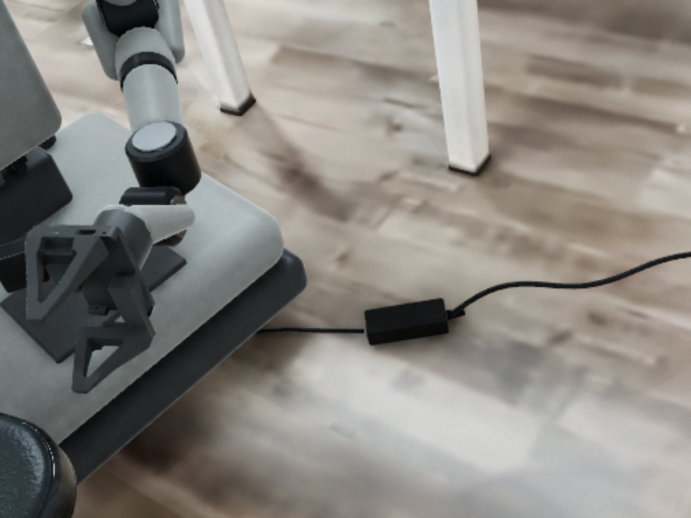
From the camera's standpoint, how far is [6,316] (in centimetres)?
105.4

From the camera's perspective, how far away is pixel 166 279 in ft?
3.442

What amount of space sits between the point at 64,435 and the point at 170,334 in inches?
6.68

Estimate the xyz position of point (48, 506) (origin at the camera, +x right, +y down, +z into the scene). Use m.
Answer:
(-0.221, 0.185, 0.628)

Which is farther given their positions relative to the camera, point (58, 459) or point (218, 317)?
point (218, 317)

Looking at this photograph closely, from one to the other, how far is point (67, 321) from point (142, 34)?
35.3cm

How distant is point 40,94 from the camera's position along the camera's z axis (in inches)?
37.71

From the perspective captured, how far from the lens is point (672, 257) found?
1.147 metres

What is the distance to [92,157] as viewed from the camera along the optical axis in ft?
4.113

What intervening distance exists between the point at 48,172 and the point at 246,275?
311 millimetres

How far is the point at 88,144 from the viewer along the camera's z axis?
128.0 centimetres

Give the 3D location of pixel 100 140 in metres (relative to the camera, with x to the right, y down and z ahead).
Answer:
(-0.372, -0.181, 1.281)

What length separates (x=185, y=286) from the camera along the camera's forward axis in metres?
1.048

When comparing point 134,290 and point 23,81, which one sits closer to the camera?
point 134,290

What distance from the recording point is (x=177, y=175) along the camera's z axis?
0.827m

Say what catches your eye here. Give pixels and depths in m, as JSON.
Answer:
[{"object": "black power adapter brick", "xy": [378, 324], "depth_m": 1.174}]

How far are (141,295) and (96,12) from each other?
43.2 cm

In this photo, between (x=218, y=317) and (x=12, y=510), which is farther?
(x=218, y=317)
